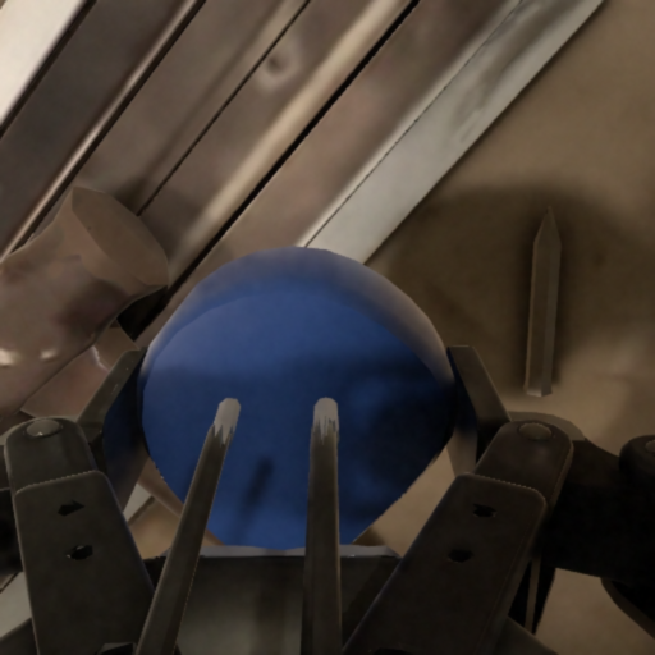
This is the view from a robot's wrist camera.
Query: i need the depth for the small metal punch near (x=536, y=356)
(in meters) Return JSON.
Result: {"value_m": 0.240}
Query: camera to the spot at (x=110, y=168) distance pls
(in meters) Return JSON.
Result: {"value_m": 0.221}
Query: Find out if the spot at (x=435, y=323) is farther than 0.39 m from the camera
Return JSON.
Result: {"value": false}
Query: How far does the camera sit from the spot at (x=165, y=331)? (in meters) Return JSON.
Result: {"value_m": 0.133}
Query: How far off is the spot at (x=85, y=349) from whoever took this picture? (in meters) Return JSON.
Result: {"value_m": 0.206}
